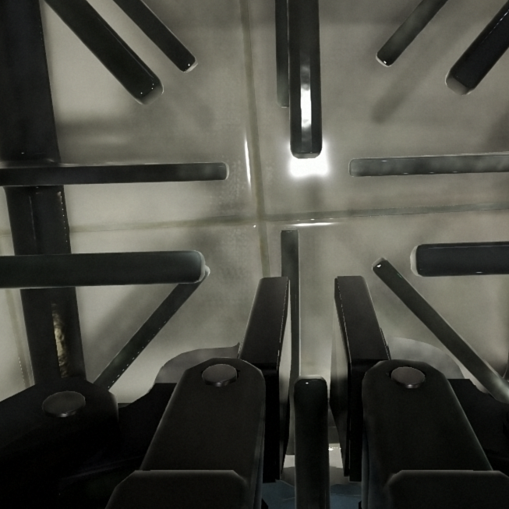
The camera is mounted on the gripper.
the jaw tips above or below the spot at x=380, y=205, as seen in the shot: below
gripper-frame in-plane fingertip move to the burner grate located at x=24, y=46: 10.7 centimeters to the left, then 6.2 centimeters up
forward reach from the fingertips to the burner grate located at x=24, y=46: 10.2 centimeters
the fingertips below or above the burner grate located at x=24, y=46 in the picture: below
